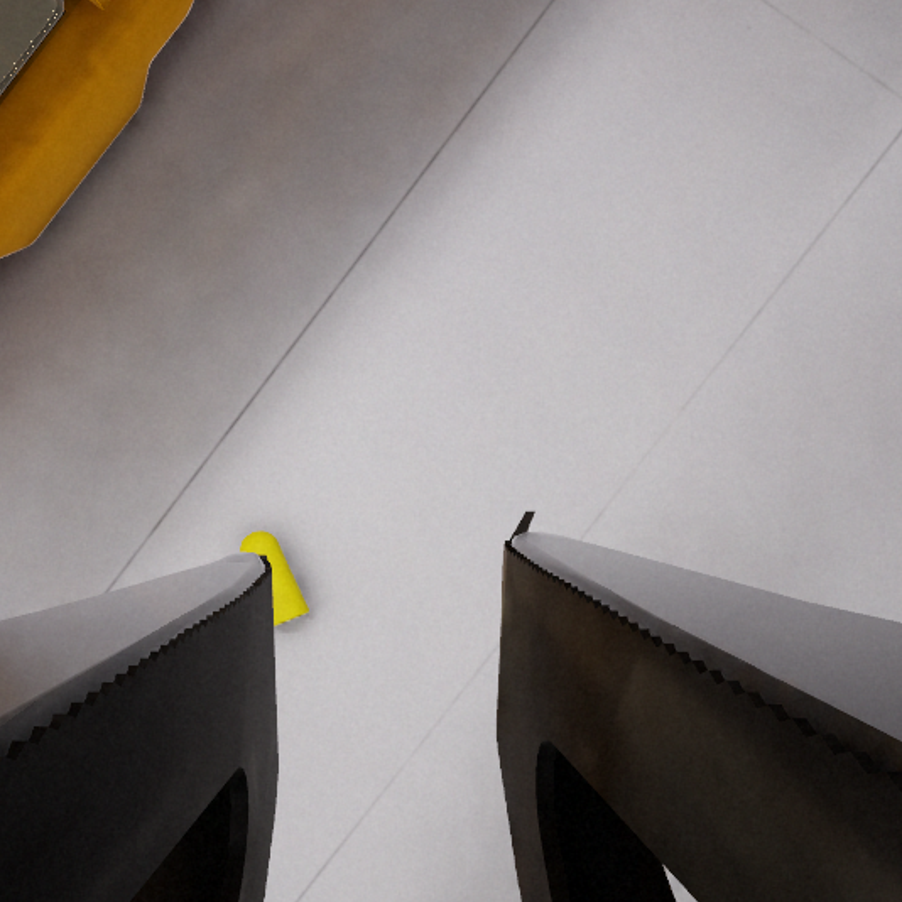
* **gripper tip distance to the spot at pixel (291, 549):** 16.5 cm
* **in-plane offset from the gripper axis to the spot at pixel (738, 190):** right 8.9 cm, up 1.9 cm
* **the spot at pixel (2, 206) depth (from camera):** 22.1 cm
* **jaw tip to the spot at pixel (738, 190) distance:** 19.9 cm
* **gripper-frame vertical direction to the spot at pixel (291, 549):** down
